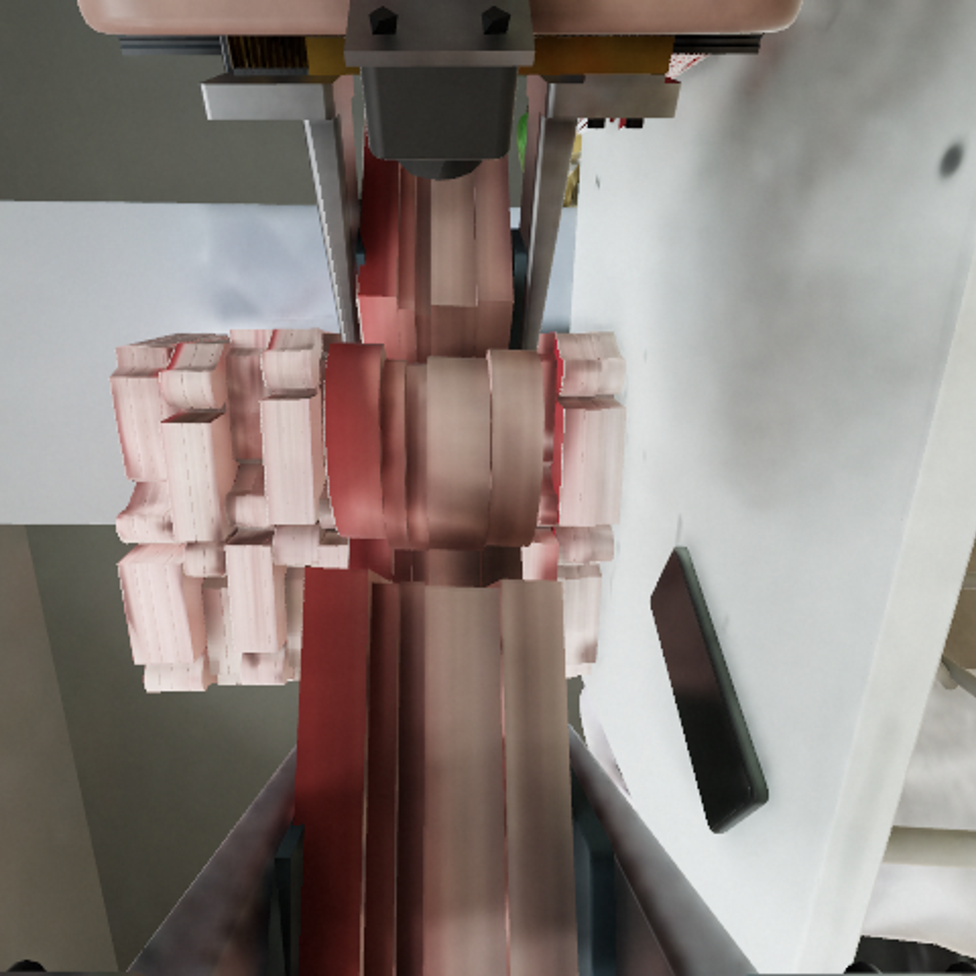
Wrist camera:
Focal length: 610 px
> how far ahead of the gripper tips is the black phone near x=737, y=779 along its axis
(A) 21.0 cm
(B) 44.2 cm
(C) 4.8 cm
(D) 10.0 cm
A
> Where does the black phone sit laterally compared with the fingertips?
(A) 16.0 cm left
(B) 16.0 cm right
B
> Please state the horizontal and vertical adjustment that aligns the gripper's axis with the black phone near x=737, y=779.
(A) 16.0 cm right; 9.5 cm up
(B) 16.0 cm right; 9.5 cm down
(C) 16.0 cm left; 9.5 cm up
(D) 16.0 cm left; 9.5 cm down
B
